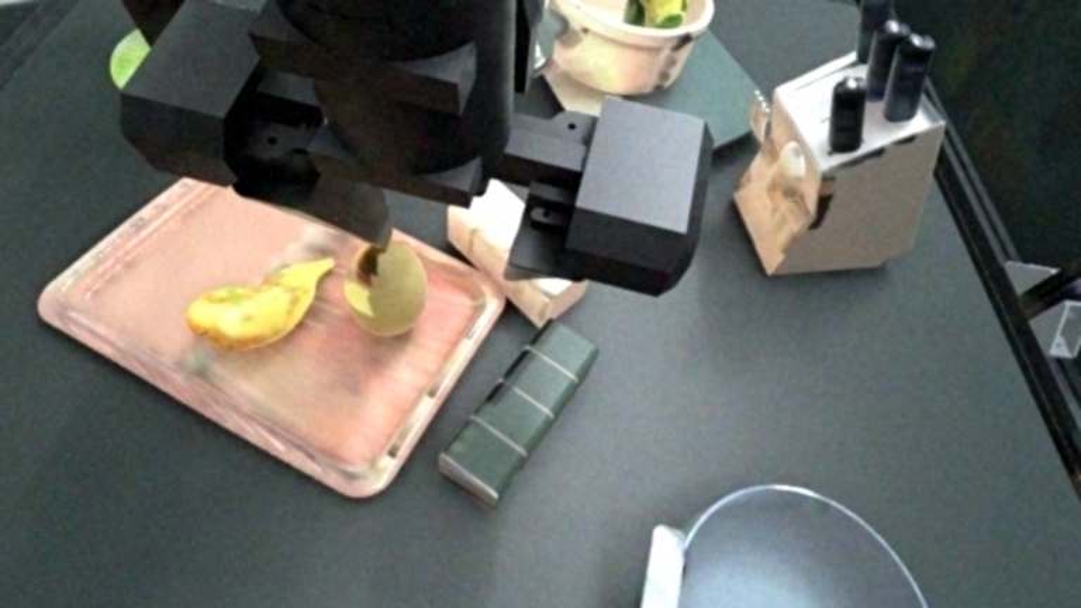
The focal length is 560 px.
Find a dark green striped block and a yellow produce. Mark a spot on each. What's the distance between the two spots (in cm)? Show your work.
Dark green striped block: at (538, 400), depth ≈ 28.3 cm
Yellow produce: at (247, 310), depth ≈ 28.8 cm
Offset across the image ≈ 15.8 cm
Depth offset = 28.8 − 28.3 = 0.5 cm
Distance = √(offset across the image² + depth offset²) = √(15.8² + 0.5²) = 15.8 cm
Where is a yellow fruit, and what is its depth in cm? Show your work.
Position in the image: (392, 280)
Opposite edges: (345, 287), (427, 287)
Span in the image = 427 − 345 = 82 px
True span ≈ 4.2 cm
Depth = focal length × true span / span in the image = 560 × 4.2 / 82 = 28.7 cm
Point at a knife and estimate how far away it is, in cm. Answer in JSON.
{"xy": [894, 110], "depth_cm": 28.9}
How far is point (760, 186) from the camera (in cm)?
39.2
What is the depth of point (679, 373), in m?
0.35
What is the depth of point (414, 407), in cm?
30.3
